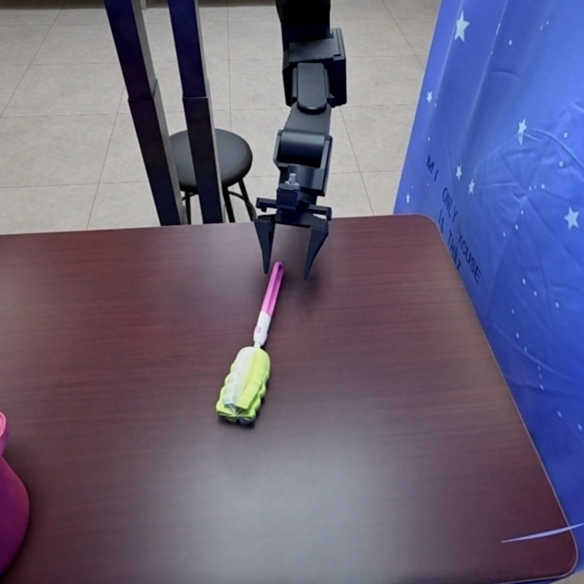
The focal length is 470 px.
Checking: how far is the point at (307, 556) from my camera right now? No need to be exact. about 20 in
How far off is the point at (117, 200) from whoever took this picture? No need to be exact. about 80 in
Give an estimate of the distance between the point at (215, 511) and the point at (130, 235). No need to be exact. about 20 in
whether the point at (403, 449) is farther from the viewer than the point at (186, 573) yes
Estimate the distance between the camera and the point at (130, 235). No need to be exact. about 33 in
How far away from the viewer does the point at (0, 279) sit? No need to be exact. about 30 in
